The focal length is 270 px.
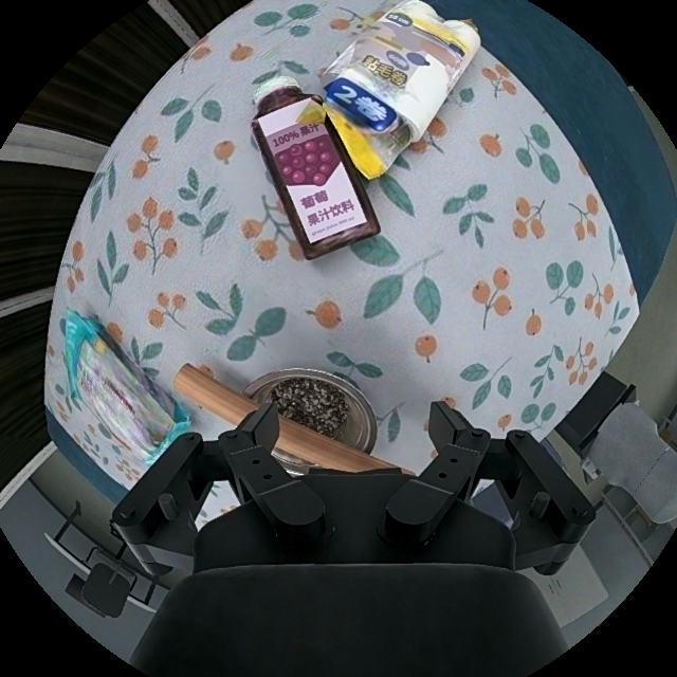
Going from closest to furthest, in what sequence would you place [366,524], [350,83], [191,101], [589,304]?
[366,524]
[350,83]
[191,101]
[589,304]

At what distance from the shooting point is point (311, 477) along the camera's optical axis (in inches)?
3.01

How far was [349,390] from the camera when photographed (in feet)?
0.713

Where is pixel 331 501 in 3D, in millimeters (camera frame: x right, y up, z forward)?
(-2, -46, 65)

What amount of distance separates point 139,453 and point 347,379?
0.274 metres

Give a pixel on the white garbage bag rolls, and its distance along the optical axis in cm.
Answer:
(404, 50), 12.0 cm

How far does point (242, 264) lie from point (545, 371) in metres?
0.366

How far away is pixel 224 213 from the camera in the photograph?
0.210 m

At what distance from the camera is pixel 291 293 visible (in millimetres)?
234

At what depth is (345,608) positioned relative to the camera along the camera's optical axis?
1.6 cm

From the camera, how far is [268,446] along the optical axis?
0.402ft

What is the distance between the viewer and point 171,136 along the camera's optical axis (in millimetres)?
178

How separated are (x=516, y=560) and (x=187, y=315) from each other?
0.965 ft

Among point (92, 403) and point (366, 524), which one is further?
point (92, 403)

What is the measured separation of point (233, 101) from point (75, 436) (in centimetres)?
61.3

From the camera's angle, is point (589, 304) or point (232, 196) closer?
point (232, 196)

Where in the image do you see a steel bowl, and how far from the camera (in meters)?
(357, 435), 0.251 meters

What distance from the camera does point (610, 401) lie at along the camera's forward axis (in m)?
0.302

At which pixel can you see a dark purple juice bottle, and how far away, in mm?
[318, 159], 162 mm

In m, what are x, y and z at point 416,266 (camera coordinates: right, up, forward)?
(0.070, 0.065, 0.226)
